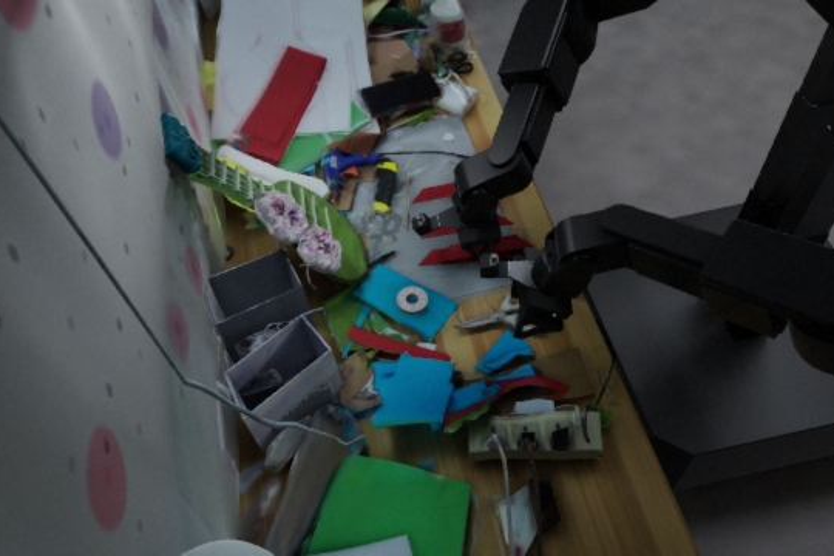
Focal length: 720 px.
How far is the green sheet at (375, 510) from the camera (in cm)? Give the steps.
Real size ≈ 19.6 cm
Endpoints: (326, 504), (466, 523)
Size in the image = √((466 − 326)² + (523 − 504)²) = 141 px
Depth = focal length × real size ÷ size in the image = 720 × 19.6 ÷ 141 = 100.1 cm
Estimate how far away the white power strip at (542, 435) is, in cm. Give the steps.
Real size ≈ 18.4 cm
Endpoints: (469, 437), (600, 434)
Size in the image = √((600 − 469)² + (437 − 434)²) = 131 px
Depth = focal length × real size ÷ size in the image = 720 × 18.4 ÷ 131 = 101.1 cm
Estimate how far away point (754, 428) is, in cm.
149.2
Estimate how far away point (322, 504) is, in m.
1.016
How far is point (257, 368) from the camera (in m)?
1.082
